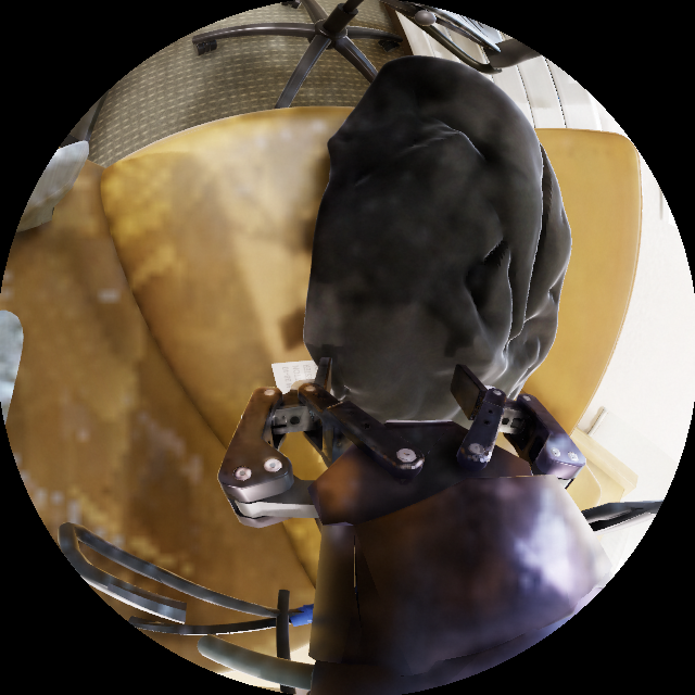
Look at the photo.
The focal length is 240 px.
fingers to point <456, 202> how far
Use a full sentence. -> Point <456, 202> lies roughly 129 mm from the fingertips.
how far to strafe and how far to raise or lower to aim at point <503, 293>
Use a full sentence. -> The in-plane displacement between the gripper axis and point <503, 293> amounts to 88 mm right and 56 mm up.
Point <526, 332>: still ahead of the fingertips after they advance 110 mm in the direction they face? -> no
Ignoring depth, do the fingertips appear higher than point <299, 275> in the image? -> No.
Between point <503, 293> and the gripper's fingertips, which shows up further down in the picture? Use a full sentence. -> In the picture, the gripper's fingertips appear further down.
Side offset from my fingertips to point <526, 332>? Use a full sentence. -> The off-center distance of point <526, 332> from the gripper centerline is 176 mm right.
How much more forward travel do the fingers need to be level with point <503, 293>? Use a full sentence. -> The approach depth from the fingertips to point <503, 293> is about 9 mm.
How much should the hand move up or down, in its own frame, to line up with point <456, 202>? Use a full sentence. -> For the arm to point straight at point <456, 202>, its up/down shift in the gripper's own frame is 120 mm up.
